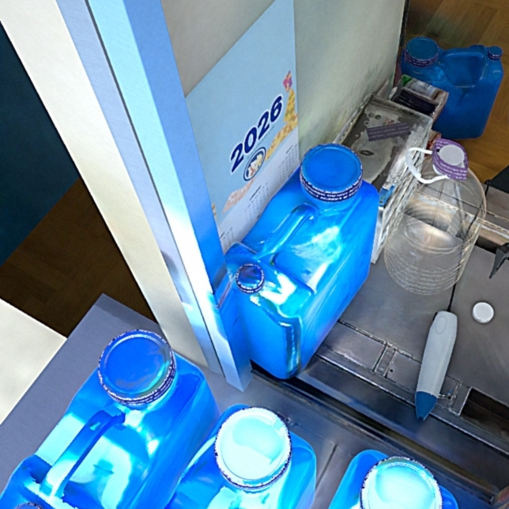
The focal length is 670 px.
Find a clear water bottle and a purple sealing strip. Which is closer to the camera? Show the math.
Clear water bottle: pixel (457, 207), depth ~ 129.0 cm
Purple sealing strip: pixel (376, 132), depth ~ 150.3 cm
Comparison: 129.0 < 150.3
Closer: clear water bottle
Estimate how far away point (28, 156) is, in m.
2.264
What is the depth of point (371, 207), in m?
1.270
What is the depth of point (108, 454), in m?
1.071
